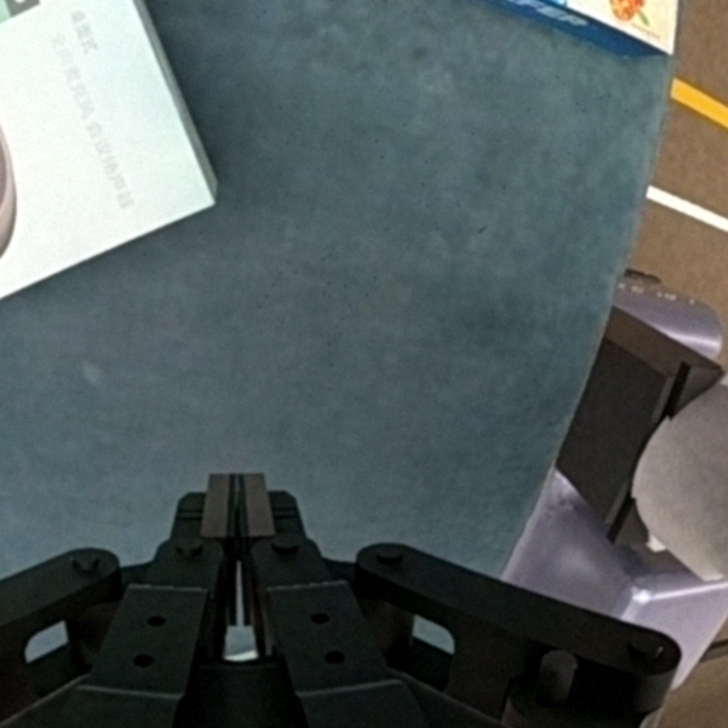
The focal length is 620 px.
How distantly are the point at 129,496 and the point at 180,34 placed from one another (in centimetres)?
30.0

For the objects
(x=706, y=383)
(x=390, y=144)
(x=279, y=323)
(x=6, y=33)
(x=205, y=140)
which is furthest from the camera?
(x=706, y=383)

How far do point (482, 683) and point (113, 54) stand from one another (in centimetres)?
24.5

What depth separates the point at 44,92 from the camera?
21.0 centimetres

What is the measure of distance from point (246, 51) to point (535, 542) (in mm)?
616

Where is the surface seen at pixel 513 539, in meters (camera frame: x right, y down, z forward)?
(0.126, 0.145, 0.493)

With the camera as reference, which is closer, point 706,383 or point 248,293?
point 248,293

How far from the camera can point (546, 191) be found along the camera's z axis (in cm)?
38.2

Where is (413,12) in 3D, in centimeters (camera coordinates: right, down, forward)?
(3.5, -20.2, 31.9)

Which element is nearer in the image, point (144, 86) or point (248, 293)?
point (144, 86)

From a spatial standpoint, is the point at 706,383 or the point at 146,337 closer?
the point at 146,337

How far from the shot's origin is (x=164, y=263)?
34.3cm

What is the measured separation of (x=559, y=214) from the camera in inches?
15.36

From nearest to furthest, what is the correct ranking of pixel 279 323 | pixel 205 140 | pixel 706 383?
pixel 205 140 < pixel 279 323 < pixel 706 383

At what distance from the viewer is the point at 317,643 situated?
75mm

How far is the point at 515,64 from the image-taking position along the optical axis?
13.58 inches

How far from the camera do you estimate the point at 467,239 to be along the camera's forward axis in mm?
381

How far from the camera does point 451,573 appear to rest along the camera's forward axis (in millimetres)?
103

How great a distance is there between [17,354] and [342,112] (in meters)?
0.248

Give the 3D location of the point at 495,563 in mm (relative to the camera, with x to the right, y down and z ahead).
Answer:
(113, 168, 499)

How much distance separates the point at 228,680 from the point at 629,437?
0.498m

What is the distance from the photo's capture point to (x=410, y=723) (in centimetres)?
5.8

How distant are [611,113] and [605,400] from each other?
26.8 cm
